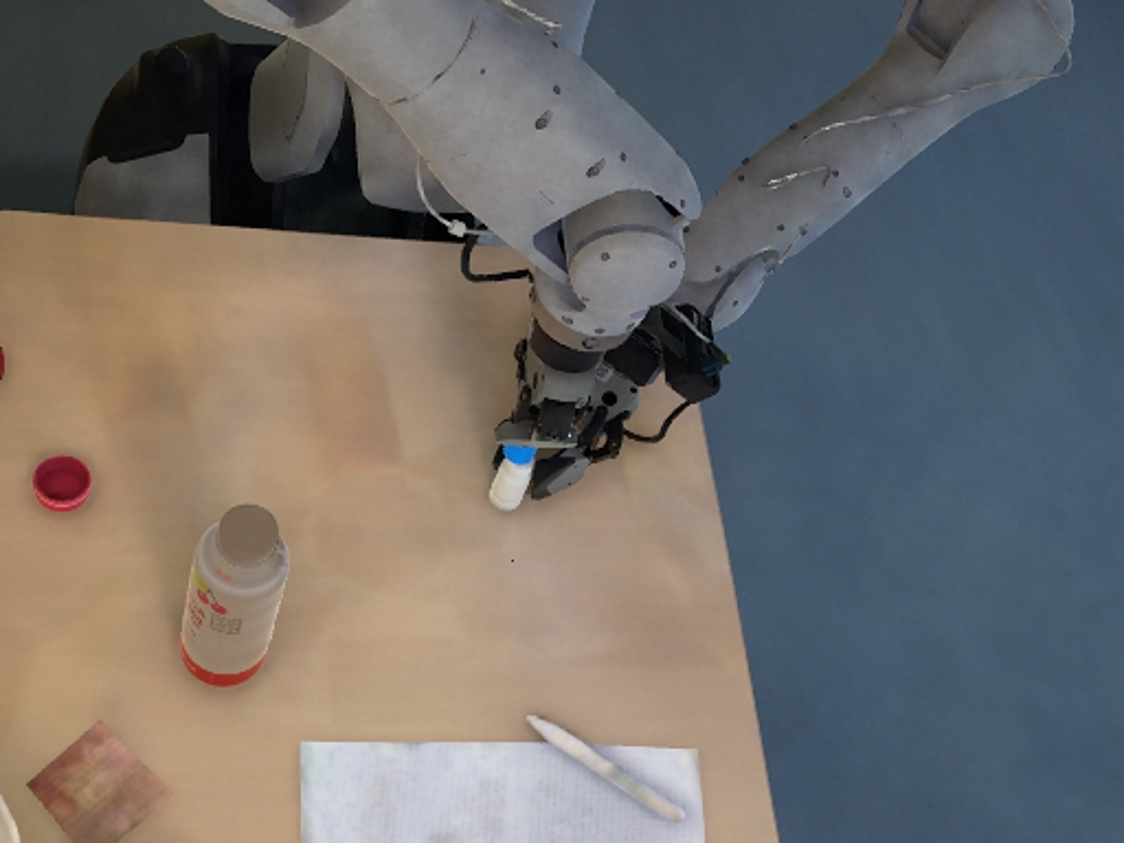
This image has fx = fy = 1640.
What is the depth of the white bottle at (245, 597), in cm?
107.0
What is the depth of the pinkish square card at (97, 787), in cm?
114.0
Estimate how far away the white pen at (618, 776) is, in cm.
119.9
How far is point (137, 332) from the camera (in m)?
1.33
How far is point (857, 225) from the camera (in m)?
2.68
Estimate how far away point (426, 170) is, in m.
1.42
